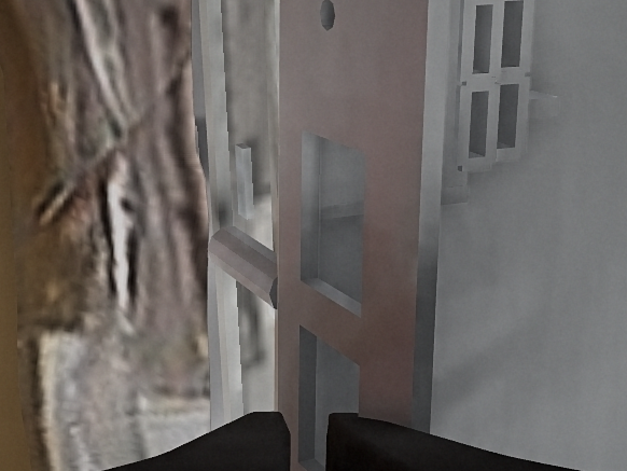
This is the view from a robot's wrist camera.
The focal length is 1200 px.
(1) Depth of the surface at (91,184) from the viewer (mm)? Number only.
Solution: 204
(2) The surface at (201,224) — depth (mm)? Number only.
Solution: 195
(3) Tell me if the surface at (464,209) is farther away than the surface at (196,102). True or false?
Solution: False.
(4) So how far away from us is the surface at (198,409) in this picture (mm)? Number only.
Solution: 203
